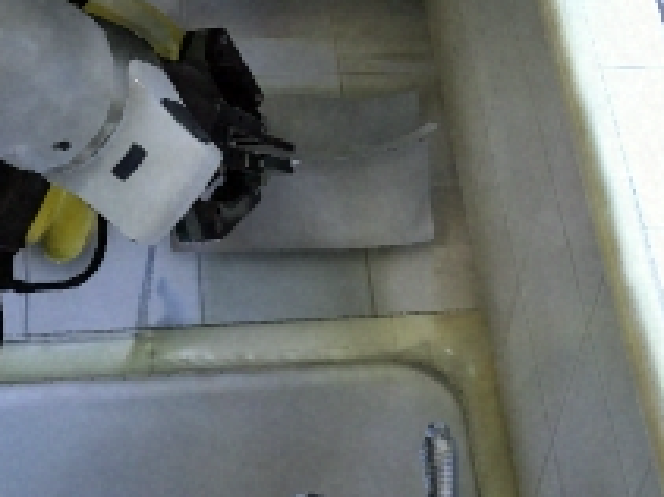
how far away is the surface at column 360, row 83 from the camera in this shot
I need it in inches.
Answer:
49.0 in
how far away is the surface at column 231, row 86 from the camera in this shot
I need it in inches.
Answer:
41.6 in
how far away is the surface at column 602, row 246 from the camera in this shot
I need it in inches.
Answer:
32.6 in
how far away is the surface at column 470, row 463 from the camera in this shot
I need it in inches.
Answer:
42.1 in
